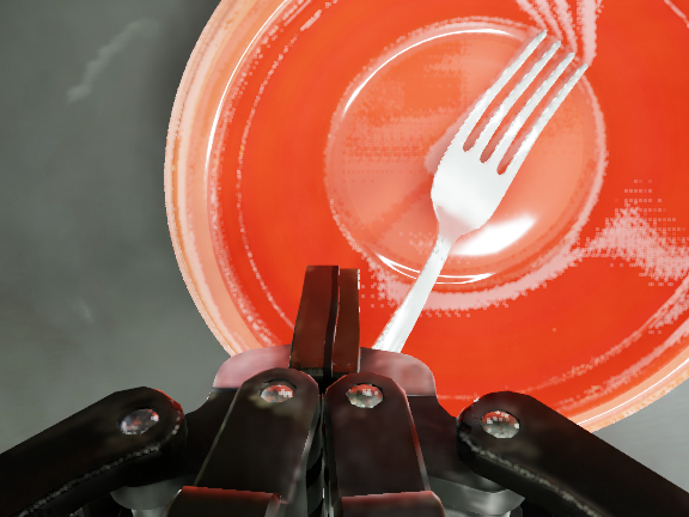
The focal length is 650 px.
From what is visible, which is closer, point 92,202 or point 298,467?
point 298,467

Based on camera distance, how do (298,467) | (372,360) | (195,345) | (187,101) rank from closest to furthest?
(298,467)
(372,360)
(187,101)
(195,345)

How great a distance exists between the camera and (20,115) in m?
0.218

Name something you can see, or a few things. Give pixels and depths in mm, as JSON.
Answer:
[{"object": "metal utensil", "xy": [458, 208], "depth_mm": 208}]

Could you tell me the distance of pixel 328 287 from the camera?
0.121 metres

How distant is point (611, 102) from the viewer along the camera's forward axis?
202mm

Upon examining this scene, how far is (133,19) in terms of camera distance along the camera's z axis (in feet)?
0.667

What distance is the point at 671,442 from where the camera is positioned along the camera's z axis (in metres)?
0.277

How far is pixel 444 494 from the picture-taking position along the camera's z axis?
0.085m

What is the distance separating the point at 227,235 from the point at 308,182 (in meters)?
0.041

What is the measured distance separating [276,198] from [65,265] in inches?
3.72

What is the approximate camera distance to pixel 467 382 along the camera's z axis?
0.728 feet

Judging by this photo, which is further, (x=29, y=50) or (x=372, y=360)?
(x=29, y=50)

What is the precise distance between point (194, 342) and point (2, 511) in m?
0.187

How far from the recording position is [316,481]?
0.096 meters

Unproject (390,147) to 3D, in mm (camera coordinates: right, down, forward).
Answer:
(16, -37, 217)

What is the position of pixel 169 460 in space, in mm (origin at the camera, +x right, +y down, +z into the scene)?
(-23, 26, 85)

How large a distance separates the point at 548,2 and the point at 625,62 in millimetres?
30
